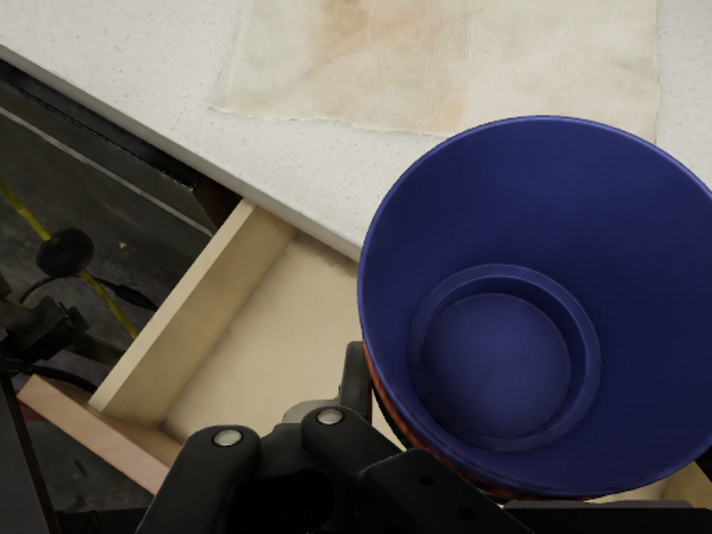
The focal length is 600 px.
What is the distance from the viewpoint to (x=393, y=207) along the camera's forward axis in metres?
0.13

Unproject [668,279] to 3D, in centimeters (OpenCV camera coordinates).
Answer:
(7.3, 0.3, 13.9)

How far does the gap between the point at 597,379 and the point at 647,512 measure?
0.08 m

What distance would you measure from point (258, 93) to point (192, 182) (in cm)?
9.2

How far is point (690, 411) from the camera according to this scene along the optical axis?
117mm

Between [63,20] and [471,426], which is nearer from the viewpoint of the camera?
[471,426]

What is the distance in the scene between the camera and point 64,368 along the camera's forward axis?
4.154 feet

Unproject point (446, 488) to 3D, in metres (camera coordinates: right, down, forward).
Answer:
(0.013, 0.033, 0.087)

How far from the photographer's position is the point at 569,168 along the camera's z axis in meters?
0.14

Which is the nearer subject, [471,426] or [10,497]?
[471,426]

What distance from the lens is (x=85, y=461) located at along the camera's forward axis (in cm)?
119.4

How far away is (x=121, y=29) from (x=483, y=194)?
379 millimetres

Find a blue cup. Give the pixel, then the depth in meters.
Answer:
(614,286), 0.159 meters

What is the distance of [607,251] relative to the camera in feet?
0.51

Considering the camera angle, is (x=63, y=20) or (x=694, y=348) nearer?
(x=694, y=348)

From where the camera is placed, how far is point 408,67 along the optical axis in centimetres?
41.2

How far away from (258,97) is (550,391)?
0.30 m

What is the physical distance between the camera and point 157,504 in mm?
93
